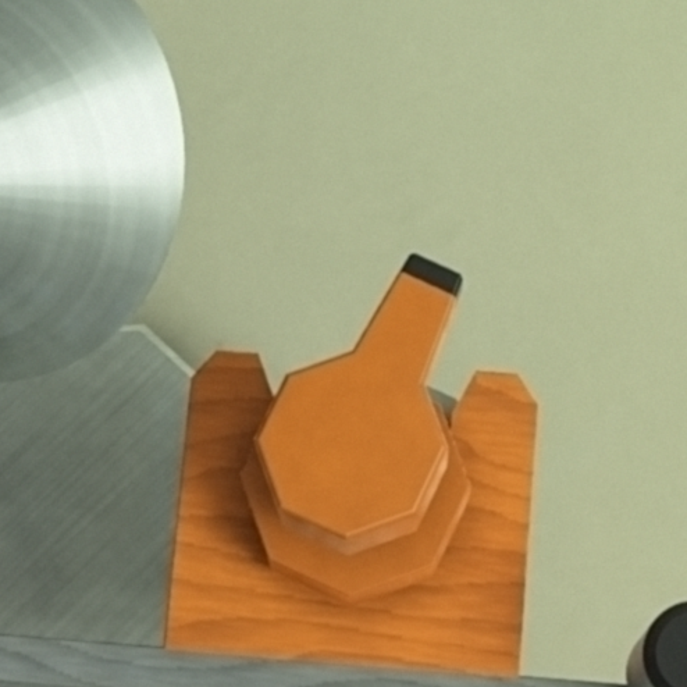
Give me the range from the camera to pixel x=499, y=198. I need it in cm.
55.4
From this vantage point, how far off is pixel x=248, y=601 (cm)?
35.5
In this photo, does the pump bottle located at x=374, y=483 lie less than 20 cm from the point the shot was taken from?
no
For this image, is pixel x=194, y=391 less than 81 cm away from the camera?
yes
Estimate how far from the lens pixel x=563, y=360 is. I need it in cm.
54.7
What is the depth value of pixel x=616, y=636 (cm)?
53.5
